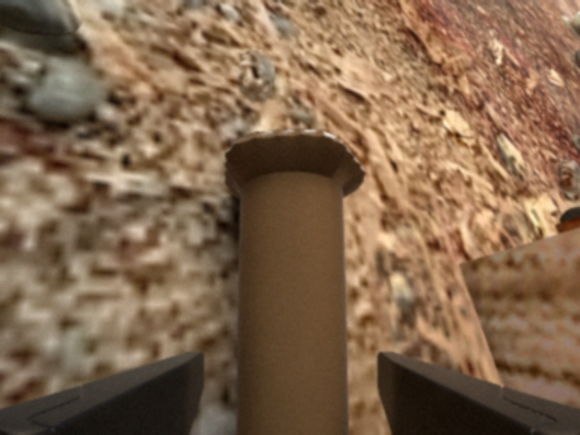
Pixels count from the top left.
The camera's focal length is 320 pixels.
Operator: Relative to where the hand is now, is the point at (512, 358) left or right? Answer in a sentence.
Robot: I'd say right.
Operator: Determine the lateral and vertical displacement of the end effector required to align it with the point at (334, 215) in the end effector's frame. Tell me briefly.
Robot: 0.5 inches right and 1.7 inches up, then it's aligned.
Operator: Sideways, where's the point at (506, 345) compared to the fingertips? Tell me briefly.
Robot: 2.5 inches right, roughly.
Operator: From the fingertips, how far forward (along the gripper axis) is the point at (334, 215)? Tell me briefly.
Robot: Around 0.4 inches forward.
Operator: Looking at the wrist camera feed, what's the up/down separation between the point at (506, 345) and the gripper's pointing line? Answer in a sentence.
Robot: Go 0.2 inches up.
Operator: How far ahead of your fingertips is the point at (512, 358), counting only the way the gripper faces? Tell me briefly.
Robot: 0.2 inches forward.
